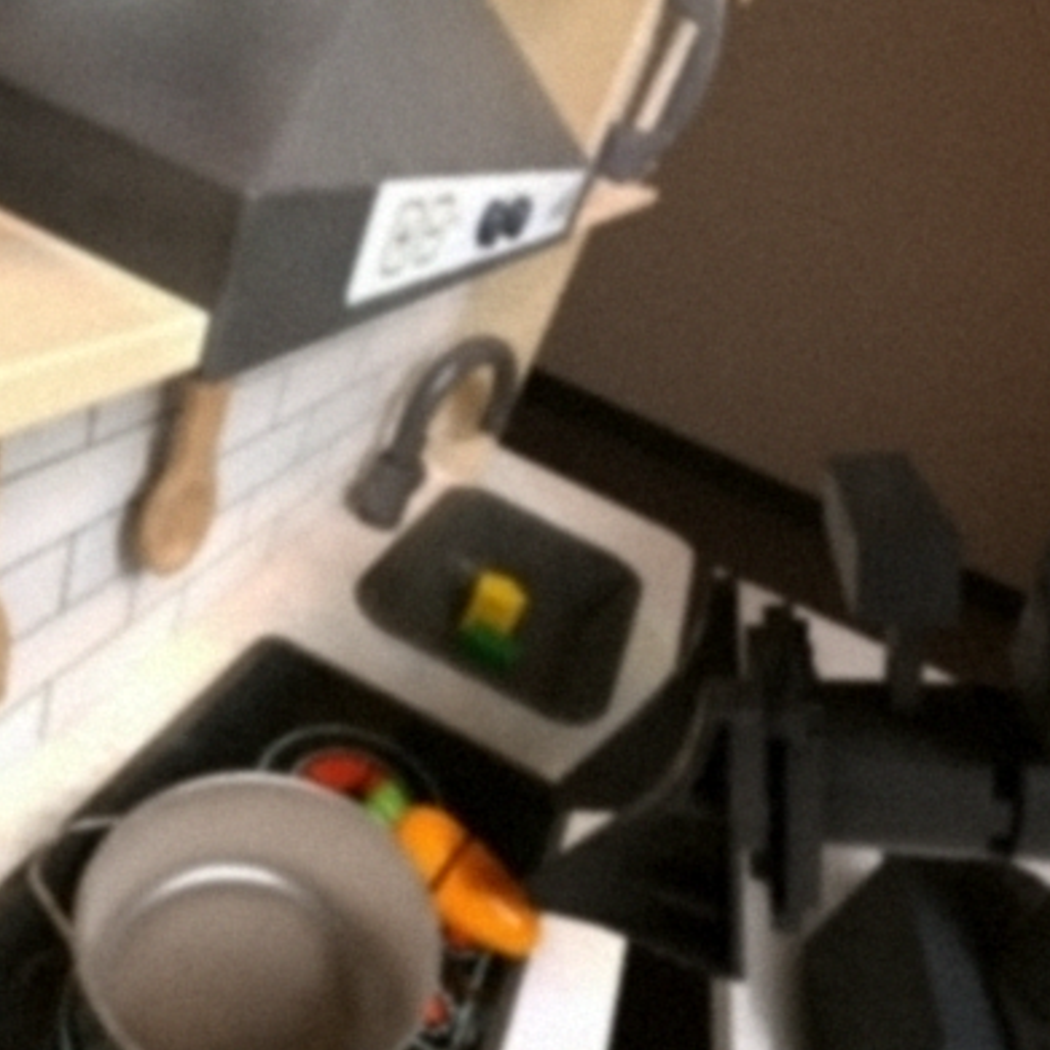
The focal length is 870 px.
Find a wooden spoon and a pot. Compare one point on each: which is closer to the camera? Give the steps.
Wooden spoon: pixel (175, 516), depth ≈ 34.9 cm
Pot: pixel (243, 1016), depth ≈ 31.0 cm
Depths: 31.0 < 34.9
Closer to the camera: pot
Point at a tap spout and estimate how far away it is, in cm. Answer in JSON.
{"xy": [492, 420], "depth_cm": 68.9}
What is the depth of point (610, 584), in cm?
72.2
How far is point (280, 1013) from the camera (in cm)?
31.6
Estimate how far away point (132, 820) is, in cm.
30.0
